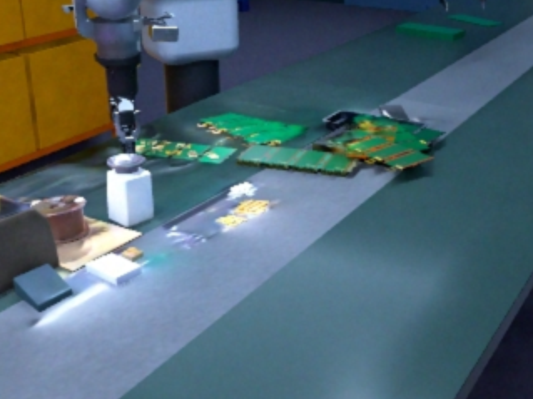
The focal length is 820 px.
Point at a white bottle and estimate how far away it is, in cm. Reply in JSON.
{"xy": [124, 201], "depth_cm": 116.6}
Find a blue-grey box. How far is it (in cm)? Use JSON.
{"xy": [49, 284], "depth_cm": 100.0}
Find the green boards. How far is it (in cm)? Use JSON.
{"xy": [375, 141], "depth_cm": 148.5}
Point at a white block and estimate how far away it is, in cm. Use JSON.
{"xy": [112, 272], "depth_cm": 103.3}
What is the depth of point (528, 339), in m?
2.289
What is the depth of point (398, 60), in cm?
218.1
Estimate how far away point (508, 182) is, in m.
1.374
